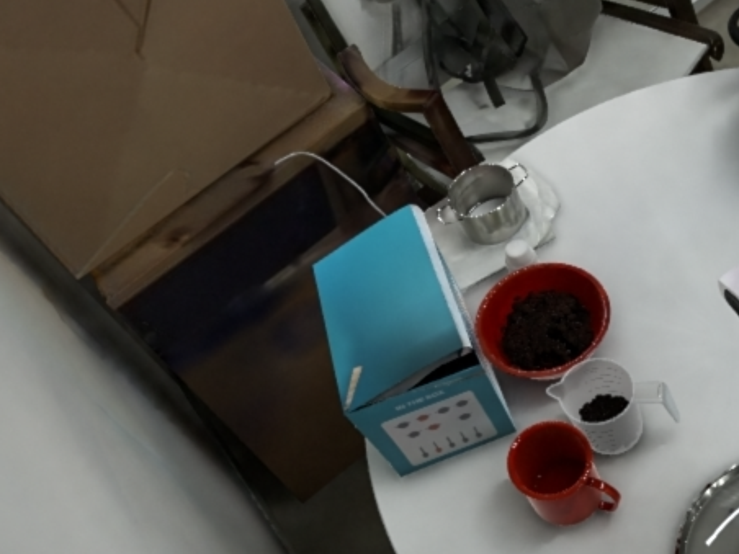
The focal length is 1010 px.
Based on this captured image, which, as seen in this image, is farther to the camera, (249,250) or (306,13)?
(306,13)

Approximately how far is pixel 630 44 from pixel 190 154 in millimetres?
792

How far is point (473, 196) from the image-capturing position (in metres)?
1.42

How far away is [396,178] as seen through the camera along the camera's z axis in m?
1.78

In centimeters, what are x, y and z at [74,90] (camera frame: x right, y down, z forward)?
(-42.2, -26.6, 142.2)

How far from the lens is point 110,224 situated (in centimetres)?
158.4

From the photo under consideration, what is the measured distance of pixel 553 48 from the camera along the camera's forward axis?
5.775 ft

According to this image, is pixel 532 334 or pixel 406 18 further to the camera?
pixel 406 18

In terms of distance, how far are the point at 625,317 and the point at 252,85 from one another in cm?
69.7

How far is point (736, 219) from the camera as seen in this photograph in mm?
1270

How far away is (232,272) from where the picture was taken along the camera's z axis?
1.70 meters

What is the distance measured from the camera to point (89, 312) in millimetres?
1970

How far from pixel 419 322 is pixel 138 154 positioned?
640 millimetres

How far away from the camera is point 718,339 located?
1.18m

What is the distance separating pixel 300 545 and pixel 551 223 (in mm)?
1029

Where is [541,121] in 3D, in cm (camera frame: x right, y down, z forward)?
(29.5, -26.6, 172.8)

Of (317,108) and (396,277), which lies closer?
(396,277)
